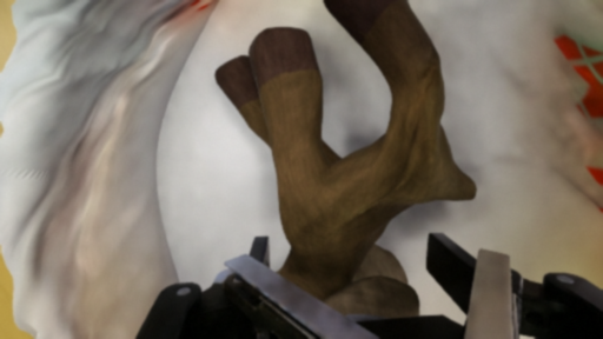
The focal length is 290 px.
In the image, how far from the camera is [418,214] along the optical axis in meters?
0.191

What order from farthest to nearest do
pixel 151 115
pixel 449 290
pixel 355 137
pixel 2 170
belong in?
1. pixel 355 137
2. pixel 151 115
3. pixel 449 290
4. pixel 2 170

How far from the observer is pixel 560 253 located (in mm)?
199

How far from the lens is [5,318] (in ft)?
0.661

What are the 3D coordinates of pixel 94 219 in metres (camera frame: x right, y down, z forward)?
(-0.093, 0.022, 0.132)

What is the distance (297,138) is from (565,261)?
208 mm

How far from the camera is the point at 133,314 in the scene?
0.493ft

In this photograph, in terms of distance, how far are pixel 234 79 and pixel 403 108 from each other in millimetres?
82

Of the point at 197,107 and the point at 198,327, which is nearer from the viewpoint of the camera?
the point at 198,327

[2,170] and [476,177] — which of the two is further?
[476,177]

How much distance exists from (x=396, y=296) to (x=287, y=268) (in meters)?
0.054

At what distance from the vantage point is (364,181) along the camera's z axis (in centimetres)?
13.1

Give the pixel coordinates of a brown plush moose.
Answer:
(403, 166)

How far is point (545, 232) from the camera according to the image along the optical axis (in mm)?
196

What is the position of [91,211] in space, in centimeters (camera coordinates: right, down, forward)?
(-9.3, 1.8, 13.0)

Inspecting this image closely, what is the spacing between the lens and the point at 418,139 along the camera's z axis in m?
0.124

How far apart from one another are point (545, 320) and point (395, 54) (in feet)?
0.369

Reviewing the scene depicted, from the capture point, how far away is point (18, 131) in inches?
3.79
